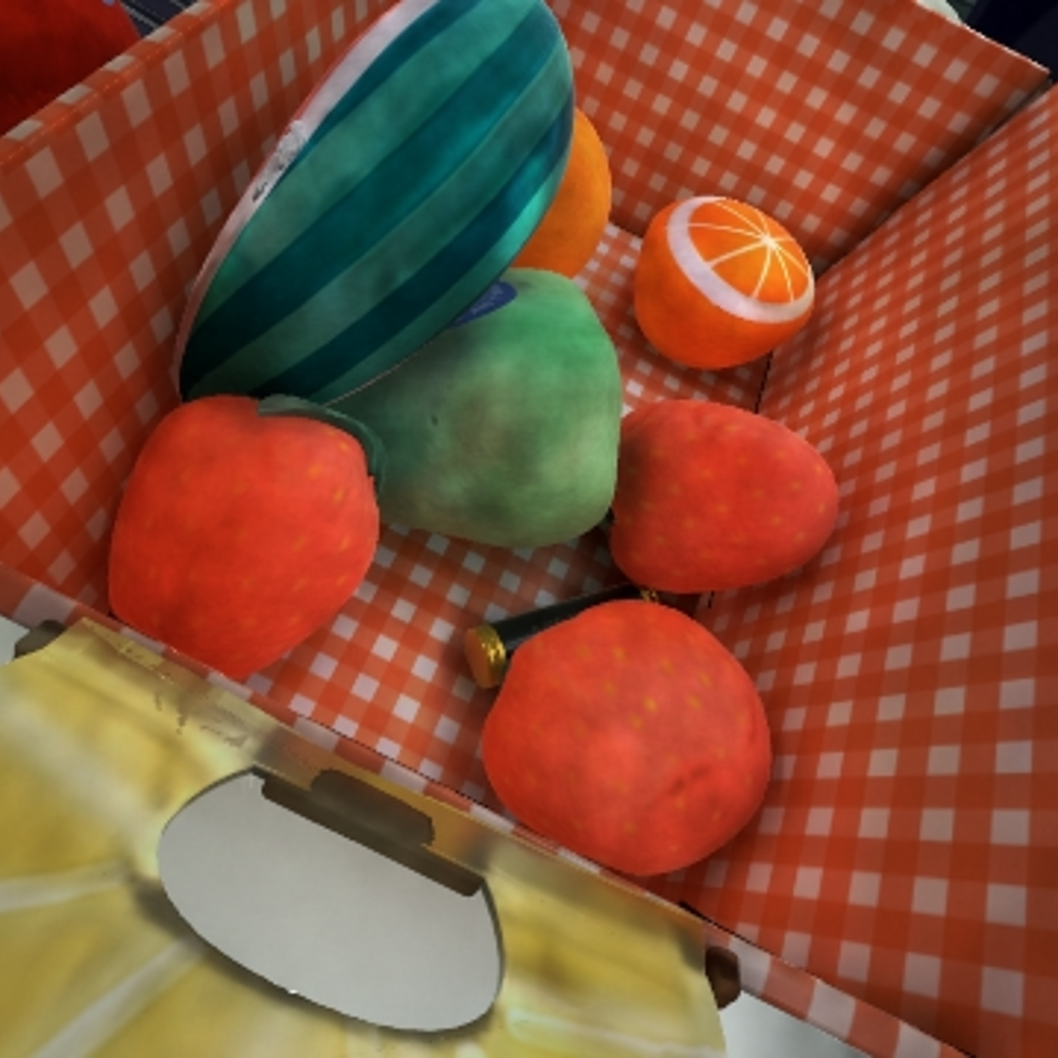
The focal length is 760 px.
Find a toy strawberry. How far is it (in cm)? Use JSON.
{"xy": [598, 750], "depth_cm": 13.7}
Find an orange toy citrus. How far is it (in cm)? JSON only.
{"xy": [706, 292], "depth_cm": 22.2}
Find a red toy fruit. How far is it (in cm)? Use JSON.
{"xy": [739, 480], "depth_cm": 17.0}
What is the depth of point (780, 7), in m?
0.227
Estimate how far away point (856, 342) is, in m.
0.223
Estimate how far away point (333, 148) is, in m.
0.132
